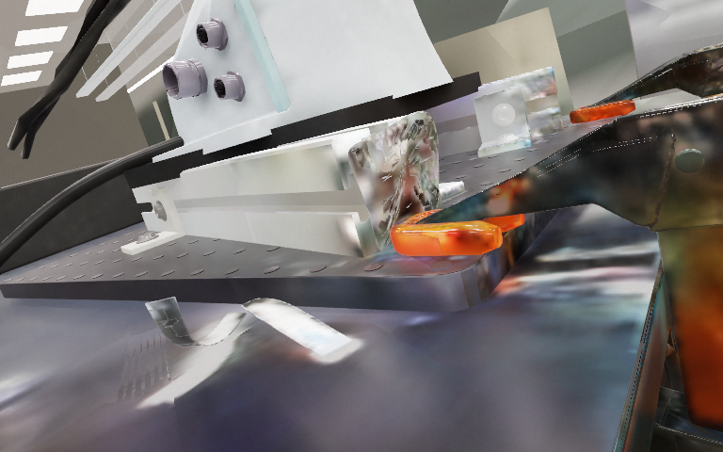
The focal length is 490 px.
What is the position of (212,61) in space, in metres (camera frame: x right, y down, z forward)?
(-0.089, -0.098, 0.294)

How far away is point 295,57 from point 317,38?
0.016 metres

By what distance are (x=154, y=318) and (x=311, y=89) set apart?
149 millimetres

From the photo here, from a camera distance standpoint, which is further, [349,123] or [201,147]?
[201,147]

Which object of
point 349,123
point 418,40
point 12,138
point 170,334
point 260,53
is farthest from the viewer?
point 12,138

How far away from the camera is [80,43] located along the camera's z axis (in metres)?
0.251

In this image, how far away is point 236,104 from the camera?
0.292 metres

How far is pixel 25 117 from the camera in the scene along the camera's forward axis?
0.965 feet

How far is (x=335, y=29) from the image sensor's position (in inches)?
10.14

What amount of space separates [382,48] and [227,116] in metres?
0.106

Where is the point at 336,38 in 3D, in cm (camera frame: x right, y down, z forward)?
(-1.3, -9.9, 25.8)

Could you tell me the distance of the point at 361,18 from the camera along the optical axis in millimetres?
261

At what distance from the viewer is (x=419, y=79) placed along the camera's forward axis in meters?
0.272

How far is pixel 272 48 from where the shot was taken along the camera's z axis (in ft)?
0.830

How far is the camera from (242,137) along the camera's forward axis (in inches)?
10.00

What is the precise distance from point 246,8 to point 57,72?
0.112 m

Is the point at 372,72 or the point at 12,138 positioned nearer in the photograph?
the point at 372,72
